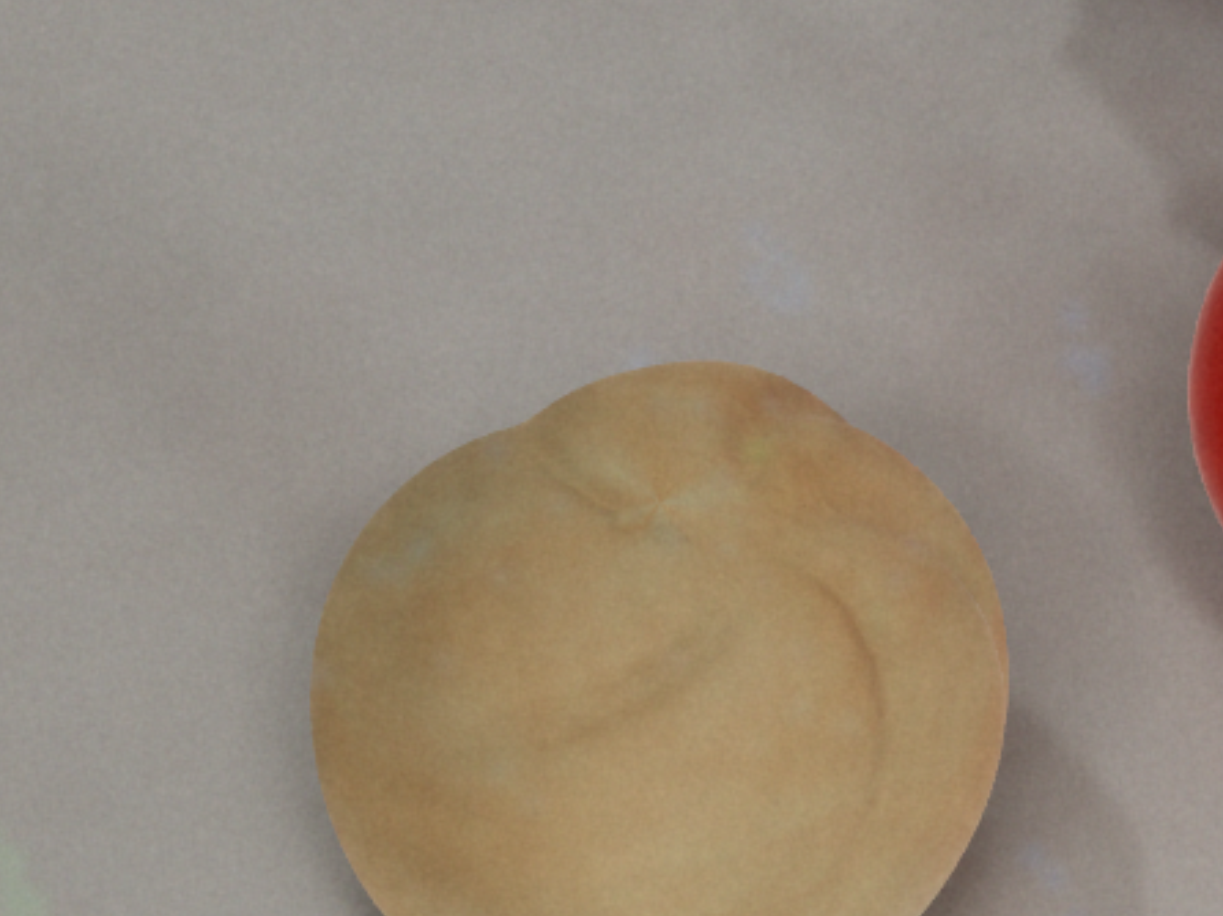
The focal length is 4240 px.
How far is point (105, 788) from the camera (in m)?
0.38
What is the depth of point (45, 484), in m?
0.41
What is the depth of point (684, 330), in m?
0.43
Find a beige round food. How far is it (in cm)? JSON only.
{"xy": [607, 689], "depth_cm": 32.7}
